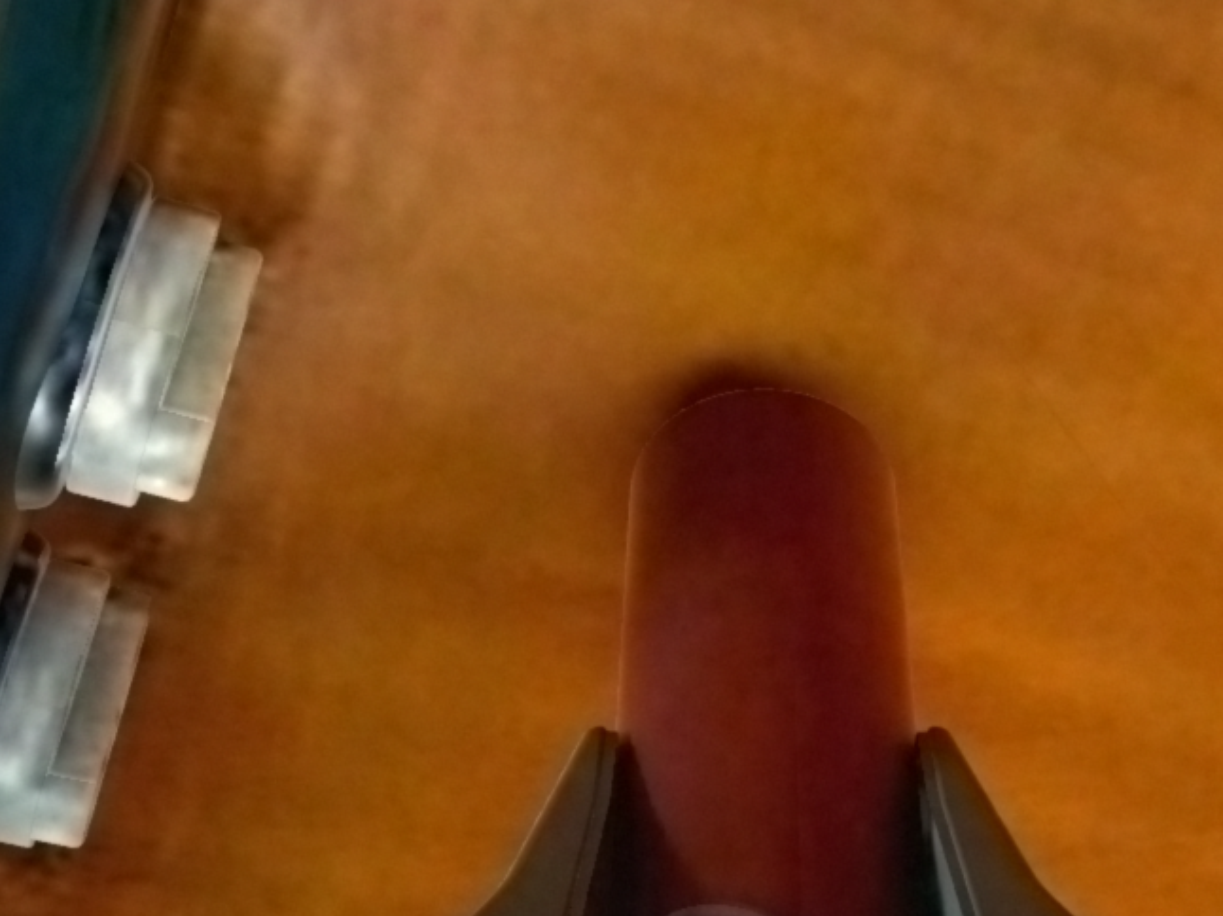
the stove knob seen at 175,360 tip-to-tip length: 3 centimeters
farther one between the dark red cylinder seen at 815,911 and the stove knob seen at 175,360: the stove knob
